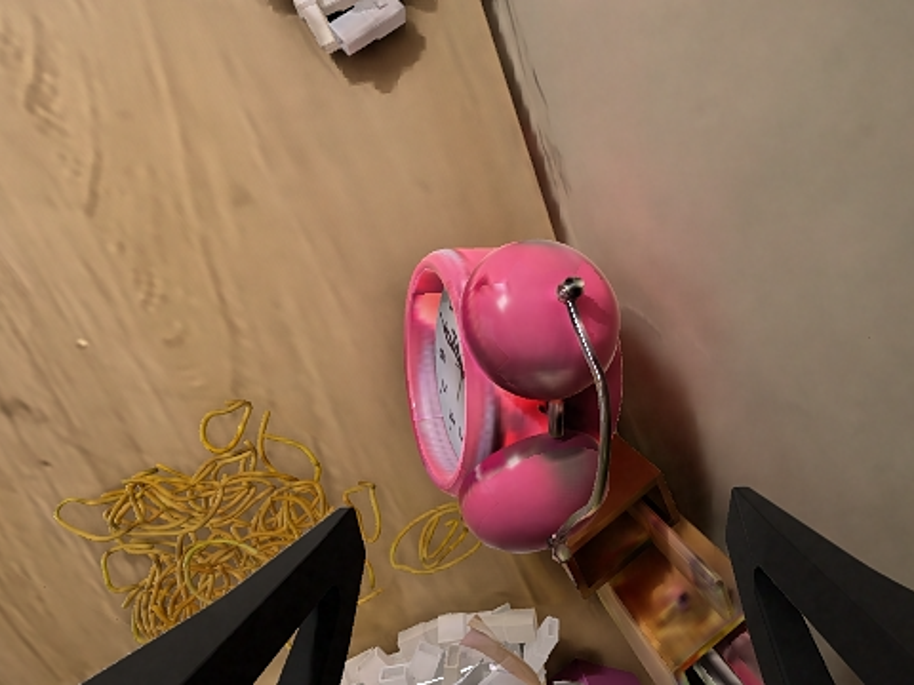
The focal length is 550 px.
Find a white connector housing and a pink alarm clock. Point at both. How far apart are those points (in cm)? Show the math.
White connector housing: at (364, 31), depth ≈ 20.6 cm
Pink alarm clock: at (528, 316), depth ≈ 14.5 cm
Gap in the image plane ≈ 12.5 cm
Depth gap = 20.6 − 14.5 = 6.1 cm
Distance = √(gap in the image plane² + depth gap²) = √(12.5² + 6.1²) = 13.9 cm
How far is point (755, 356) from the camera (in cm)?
15.8
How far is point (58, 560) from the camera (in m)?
0.23
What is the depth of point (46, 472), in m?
0.22
